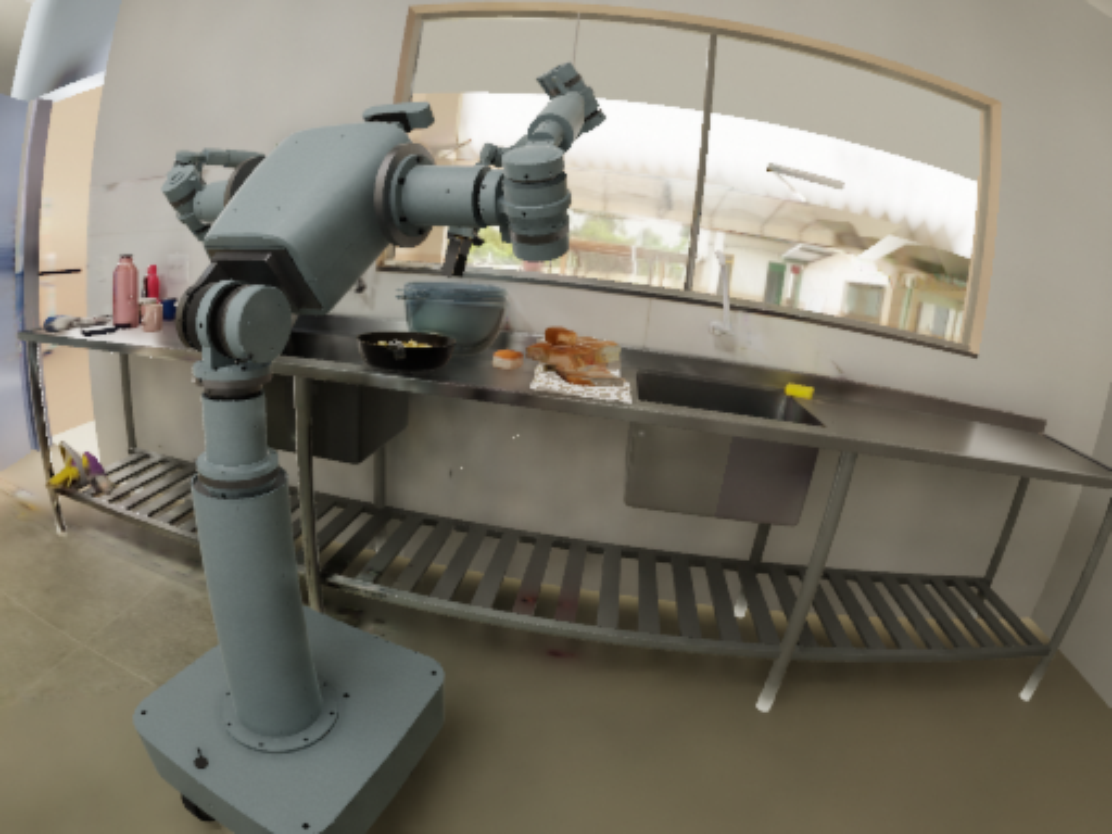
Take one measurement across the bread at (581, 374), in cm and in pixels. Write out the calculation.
Physical size ≈ 15.5 cm
Edges: (556, 374), (614, 374)
Apparent size = 614 - 556 = 58 px
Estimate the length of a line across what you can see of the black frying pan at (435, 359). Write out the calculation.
Physical size ≈ 24.8 cm
Edges: (358, 350), (453, 350)
Apparent size = 453 - 358 = 95 px
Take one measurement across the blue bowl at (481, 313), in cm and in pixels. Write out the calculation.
Physical size ≈ 27.9 cm
Edges: (406, 321), (499, 328)
Apparent size = √((499 - 406)² + (328 - 321)²) = 93 px
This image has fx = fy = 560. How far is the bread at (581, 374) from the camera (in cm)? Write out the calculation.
Distance = focal length · physical size / apparent size = 560 · 15.5 / 58 = 149.7 cm
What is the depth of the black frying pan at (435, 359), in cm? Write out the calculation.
Distance = focal length · physical size / apparent size = 560 · 24.8 / 95 = 146.2 cm
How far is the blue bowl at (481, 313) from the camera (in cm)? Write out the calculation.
Distance = focal length · physical size / apparent size = 560 · 27.9 / 93 = 168.0 cm
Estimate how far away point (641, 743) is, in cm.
134.6
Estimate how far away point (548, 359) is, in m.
1.496
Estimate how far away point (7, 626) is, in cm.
115.4
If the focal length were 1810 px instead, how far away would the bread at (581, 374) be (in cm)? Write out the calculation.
Distance = focal length · physical size / apparent size = 1810 · 15.5 / 58 = 483.7 cm
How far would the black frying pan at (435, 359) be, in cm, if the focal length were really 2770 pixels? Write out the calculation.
Distance = focal length · physical size / apparent size = 2770 · 24.8 / 95 = 723.1 cm
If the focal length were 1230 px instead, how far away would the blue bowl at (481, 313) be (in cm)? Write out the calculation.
Distance = focal length · physical size / apparent size = 1230 · 27.9 / 93 = 369.0 cm
